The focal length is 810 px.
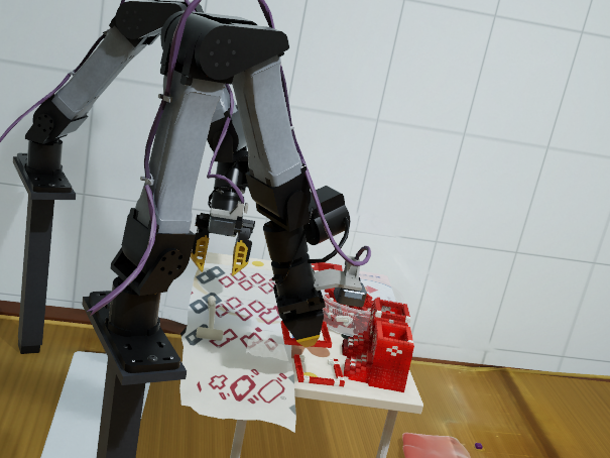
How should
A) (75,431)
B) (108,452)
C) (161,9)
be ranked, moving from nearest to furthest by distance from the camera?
(108,452) < (161,9) < (75,431)

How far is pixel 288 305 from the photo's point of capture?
114.9cm

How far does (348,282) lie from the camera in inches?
46.59

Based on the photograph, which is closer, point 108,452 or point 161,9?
point 108,452

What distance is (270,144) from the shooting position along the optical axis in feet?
3.452

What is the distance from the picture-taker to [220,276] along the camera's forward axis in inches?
61.34

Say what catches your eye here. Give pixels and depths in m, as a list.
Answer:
- small white plastic mallet (210,335): 1.309 m

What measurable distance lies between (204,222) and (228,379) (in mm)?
328

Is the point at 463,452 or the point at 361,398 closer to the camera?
the point at 361,398

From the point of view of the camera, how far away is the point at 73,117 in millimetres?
1481

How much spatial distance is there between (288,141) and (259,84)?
99mm

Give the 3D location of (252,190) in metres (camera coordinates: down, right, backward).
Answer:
(-0.054, -0.073, -1.127)

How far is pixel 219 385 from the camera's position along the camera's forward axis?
119.3cm

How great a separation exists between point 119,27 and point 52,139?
0.272 m

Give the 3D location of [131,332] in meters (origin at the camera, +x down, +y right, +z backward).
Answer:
(0.130, -0.219, -1.025)

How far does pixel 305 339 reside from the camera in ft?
3.922

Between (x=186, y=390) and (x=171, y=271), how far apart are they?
0.242 meters

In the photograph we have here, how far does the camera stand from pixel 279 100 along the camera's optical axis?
1.034 m
